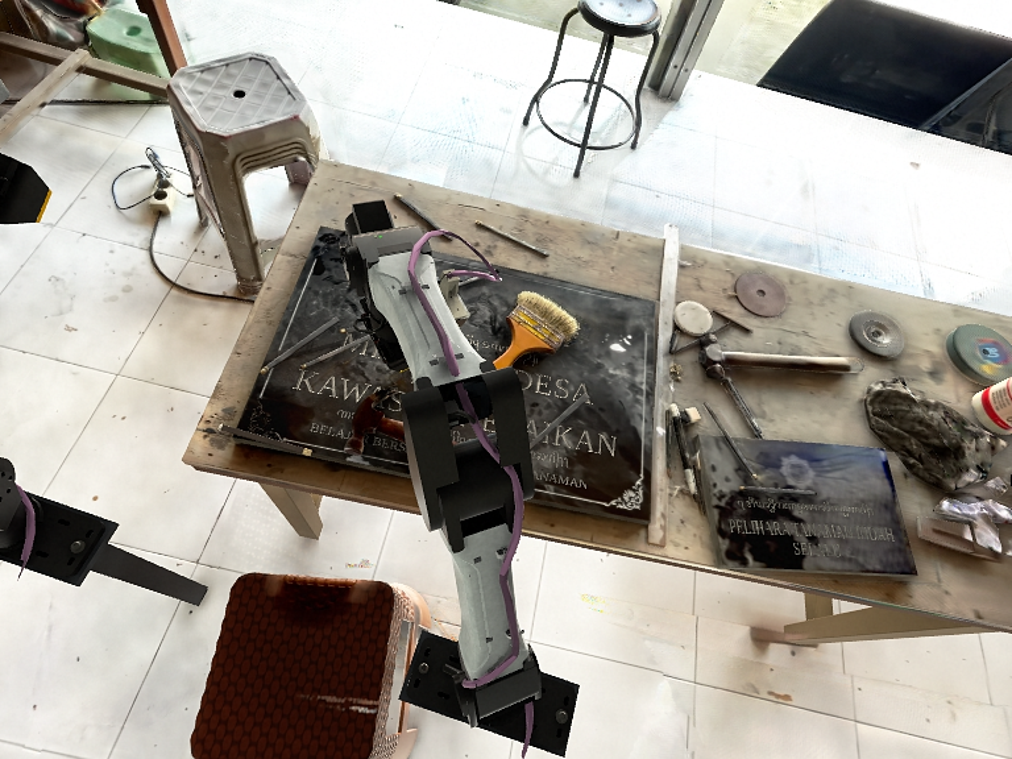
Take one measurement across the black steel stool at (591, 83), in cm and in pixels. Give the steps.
Physical size ≈ 33.6 cm
Edge pixels: (548, 74), (641, 94)
Size in pixels = √((641 − 548)² + (94 − 74)²) = 95 px
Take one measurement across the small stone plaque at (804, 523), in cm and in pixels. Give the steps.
Physical size ≈ 20.9 cm
Edge pixels: (802, 571), (808, 442)
Size in pixels = √((808 − 802)² + (571 − 442)²) = 129 px
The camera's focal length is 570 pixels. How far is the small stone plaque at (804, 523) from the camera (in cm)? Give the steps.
Depth = focal length × physical size / size in pixels = 570 × 20.9 / 129 = 92.3 cm
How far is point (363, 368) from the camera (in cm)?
87.2
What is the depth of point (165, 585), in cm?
109.8
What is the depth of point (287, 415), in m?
0.820
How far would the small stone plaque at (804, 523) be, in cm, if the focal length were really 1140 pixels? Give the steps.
Depth = focal length × physical size / size in pixels = 1140 × 20.9 / 129 = 184.7 cm
